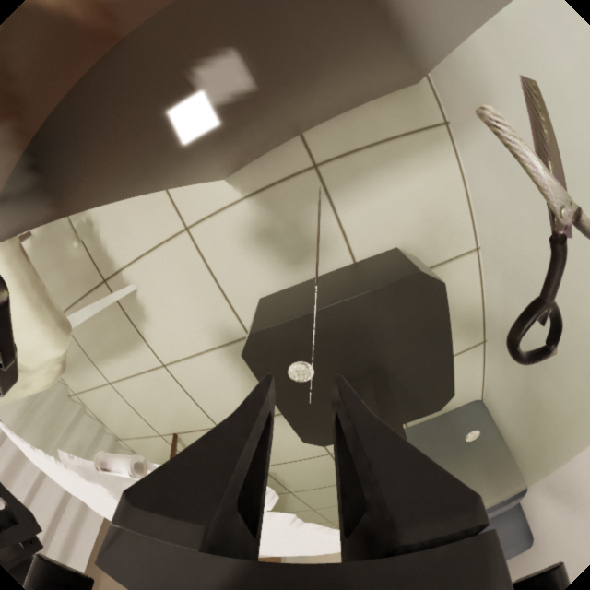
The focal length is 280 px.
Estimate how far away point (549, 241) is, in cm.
8.4
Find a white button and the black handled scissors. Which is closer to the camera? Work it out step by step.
White button: pixel (301, 372), depth ≈ 11.7 cm
Black handled scissors: pixel (554, 192), depth ≈ 7.2 cm
Compare the depths: 7.2 < 11.7
Answer: black handled scissors
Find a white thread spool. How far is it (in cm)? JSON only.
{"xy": [114, 463], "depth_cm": 15.6}
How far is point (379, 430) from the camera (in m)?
0.062
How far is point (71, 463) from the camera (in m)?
0.195
